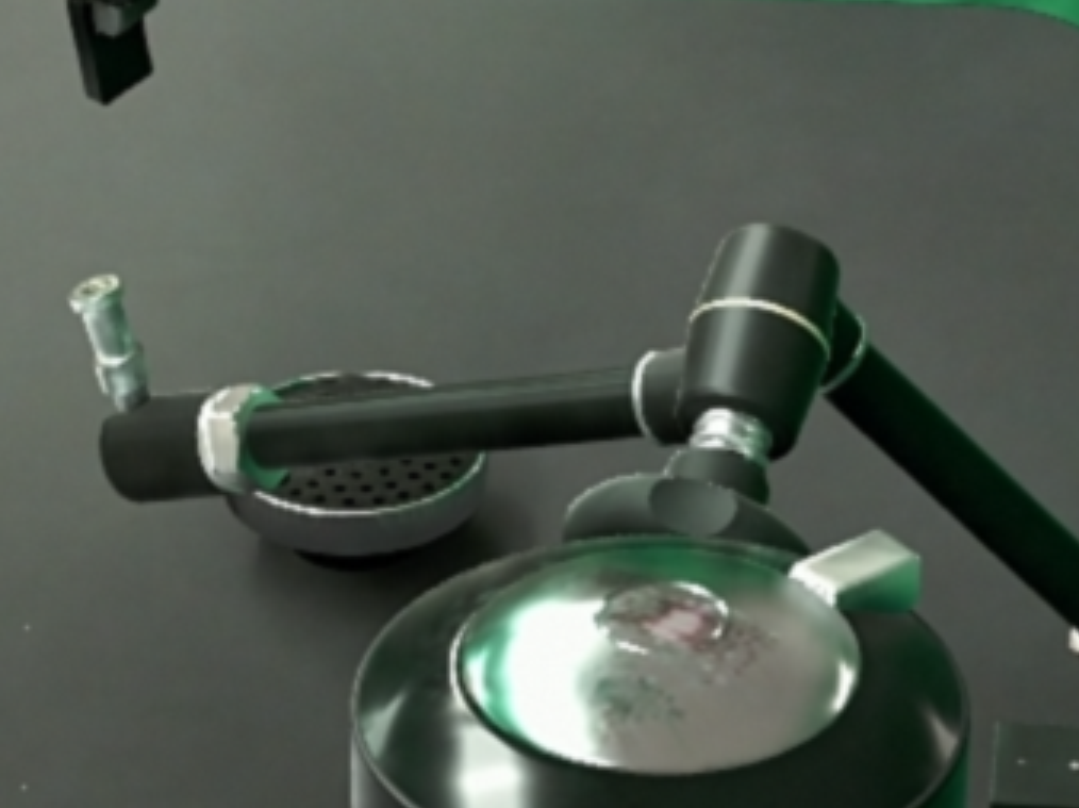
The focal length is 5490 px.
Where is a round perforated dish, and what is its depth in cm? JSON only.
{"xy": [375, 541], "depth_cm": 178.2}
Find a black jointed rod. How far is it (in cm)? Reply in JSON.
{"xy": [761, 324], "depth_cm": 149.5}
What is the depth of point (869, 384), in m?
1.535
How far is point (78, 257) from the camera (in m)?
1.990
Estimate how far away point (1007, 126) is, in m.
2.078
